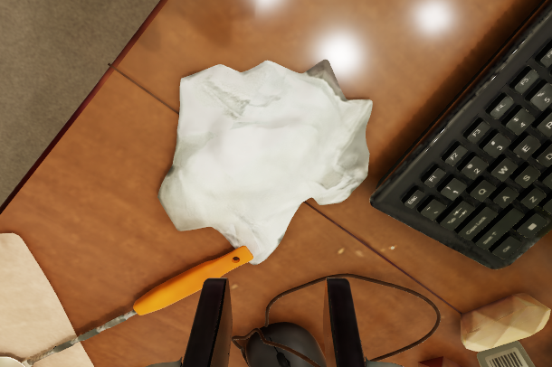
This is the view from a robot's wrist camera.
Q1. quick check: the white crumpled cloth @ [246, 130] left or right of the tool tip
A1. left

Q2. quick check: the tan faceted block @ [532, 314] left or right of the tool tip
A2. right

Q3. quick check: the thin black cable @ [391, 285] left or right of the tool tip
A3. right

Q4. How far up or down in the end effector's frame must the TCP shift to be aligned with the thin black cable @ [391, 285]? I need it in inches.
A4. down: 5.6 inches

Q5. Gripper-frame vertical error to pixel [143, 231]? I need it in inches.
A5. down: 3.5 inches

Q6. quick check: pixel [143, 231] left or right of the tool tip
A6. left

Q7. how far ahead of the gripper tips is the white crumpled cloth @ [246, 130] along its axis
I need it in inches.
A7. approximately 5.8 inches

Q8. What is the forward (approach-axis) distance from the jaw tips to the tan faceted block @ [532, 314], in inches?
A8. approximately 6.0 inches

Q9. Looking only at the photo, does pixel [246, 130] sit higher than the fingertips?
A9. yes

